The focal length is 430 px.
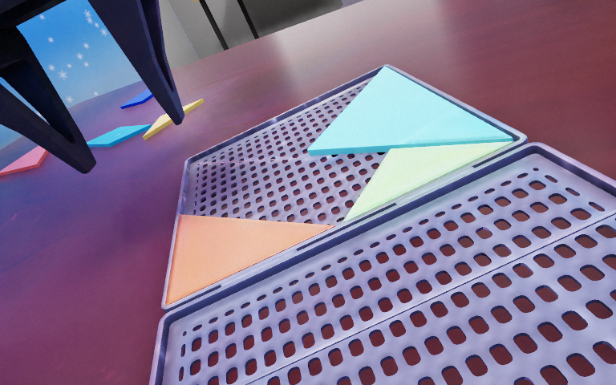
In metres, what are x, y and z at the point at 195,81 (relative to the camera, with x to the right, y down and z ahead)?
(-0.136, -0.134, 0.521)

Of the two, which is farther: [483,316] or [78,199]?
[78,199]

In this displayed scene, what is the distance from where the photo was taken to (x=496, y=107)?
0.622 ft

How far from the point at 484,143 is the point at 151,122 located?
0.356m

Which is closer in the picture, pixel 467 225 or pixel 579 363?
pixel 579 363

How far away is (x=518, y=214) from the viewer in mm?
133

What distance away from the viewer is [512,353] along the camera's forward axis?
97 mm

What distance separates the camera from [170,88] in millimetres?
212

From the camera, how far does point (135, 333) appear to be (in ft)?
0.528

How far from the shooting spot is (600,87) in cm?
17.1

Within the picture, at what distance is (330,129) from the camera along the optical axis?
0.751 ft

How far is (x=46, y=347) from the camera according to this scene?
0.177 meters

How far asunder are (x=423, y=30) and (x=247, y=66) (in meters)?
0.213

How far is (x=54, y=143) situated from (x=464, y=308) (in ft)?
0.618

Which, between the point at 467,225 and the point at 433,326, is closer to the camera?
the point at 433,326

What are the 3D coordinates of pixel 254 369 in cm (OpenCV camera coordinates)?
(-1.5, 5.1, 12.4)

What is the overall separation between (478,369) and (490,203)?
58 mm

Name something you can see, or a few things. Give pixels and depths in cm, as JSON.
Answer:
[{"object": "dark blue square", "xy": [144, 96], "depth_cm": 55.3}, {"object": "blue parallelogram", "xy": [121, 131], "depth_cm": 44.0}, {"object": "small yellow-green triangle", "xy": [389, 184], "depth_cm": 16.4}, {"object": "large pink triangle", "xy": [38, 157], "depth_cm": 50.3}, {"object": "orange triangle", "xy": [208, 250], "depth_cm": 17.7}, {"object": "yellow triangle", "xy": [156, 125], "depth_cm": 39.9}]
